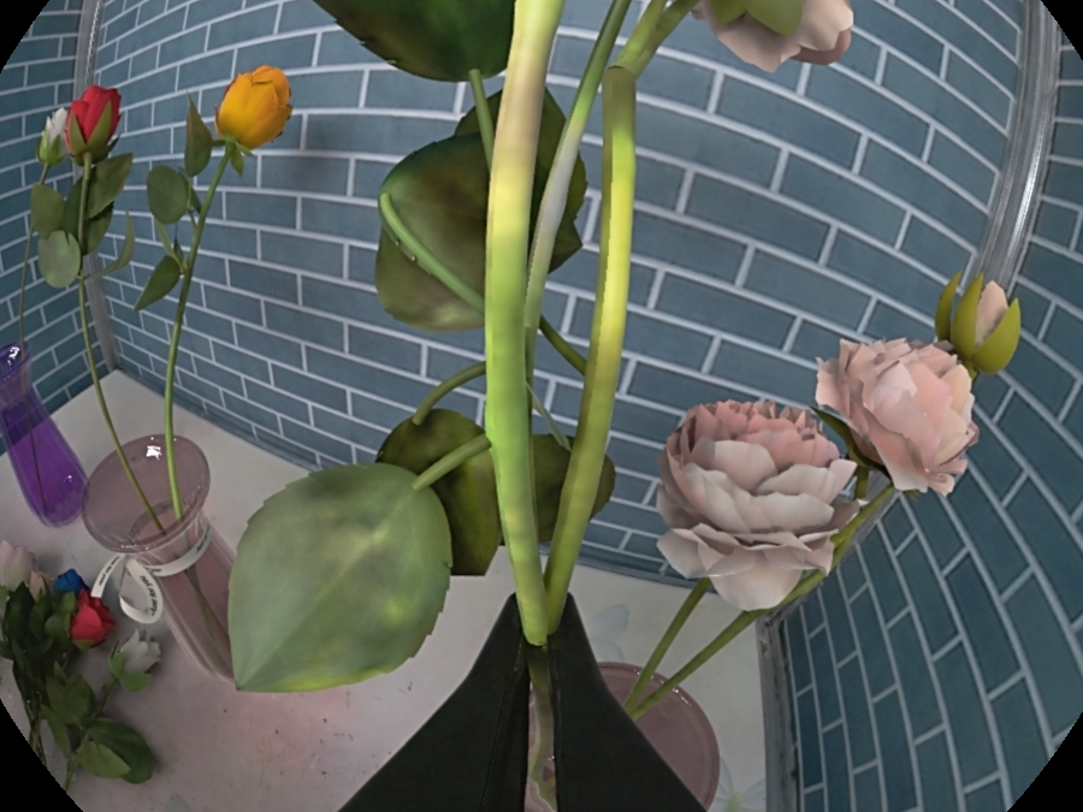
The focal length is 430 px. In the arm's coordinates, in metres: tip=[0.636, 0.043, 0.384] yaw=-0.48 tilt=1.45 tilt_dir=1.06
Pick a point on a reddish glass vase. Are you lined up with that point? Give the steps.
Reddish glass vase: at (200, 572)
Spot straight below the gripper: (470, 769)
Gap right in the picture ≈ -0.199 m
Gap up in the picture ≈ 0.053 m
Picture right, in the arm's axes = (cos(yaw), sin(yaw)) = (cos(-0.48), sin(-0.48)) = (0.887, -0.462)
Picture up, in the arm's axes = (-sin(yaw), cos(yaw)) = (0.462, 0.887)
Move = gap right × picture right + gap up × picture up = -0.199 × (0.887, -0.462) + 0.053 × (0.462, 0.887) = (-0.152, 0.139) m
New position = tip + move = (0.636, 0.043) + (-0.152, 0.139) = (0.484, 0.182) m
Distance to move = √((-0.152)² + 0.139²) = 0.206 m
Lined up (within 0.02 m)? 0.206 ≥ 0.02, so no
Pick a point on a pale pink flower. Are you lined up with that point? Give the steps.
Pale pink flower: at (727, 489)
Spot straight below the gripper: (470, 769)
Gap right in the picture ≈ 0.048 m
Gap up in the picture ≈ 0.029 m
Picture right, in the arm's axes = (cos(yaw), sin(yaw)) = (cos(-0.48), sin(-0.48)) = (0.887, -0.462)
Picture up, in the arm's axes = (-sin(yaw), cos(yaw)) = (0.462, 0.887)
Move = gap right × picture right + gap up × picture up = 0.048 × (0.887, -0.462) + 0.029 × (0.462, 0.887) = (0.056, 0.004) m
New position = tip + move = (0.636, 0.043) + (0.056, 0.004) = (0.692, 0.047) m
Distance to move = √(0.056² + 0.004²) = 0.056 m
Lined up (within 0.02 m)? 0.056 ≥ 0.02, so no
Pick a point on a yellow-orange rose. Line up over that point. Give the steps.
Yellow-orange rose: at (252, 105)
Spot straight below the gripper: (470, 769)
Gap right in the picture ≈ -0.233 m
Gap up in the picture ≈ 0.223 m
Picture right, in the arm's axes = (cos(yaw), sin(yaw)) = (cos(-0.48), sin(-0.48)) = (0.887, -0.462)
Picture up, in the arm's axes = (-sin(yaw), cos(yaw)) = (0.462, 0.887)
Move = gap right × picture right + gap up × picture up = -0.233 × (0.887, -0.462) + 0.223 × (0.462, 0.887) = (-0.104, 0.305) m
New position = tip + move = (0.636, 0.043) + (-0.104, 0.305) = (0.532, 0.348) m
Distance to move = √((-0.104)² + 0.305²) = 0.322 m
Lined up already (within 0.02 m)? 0.322 ≥ 0.02, so no
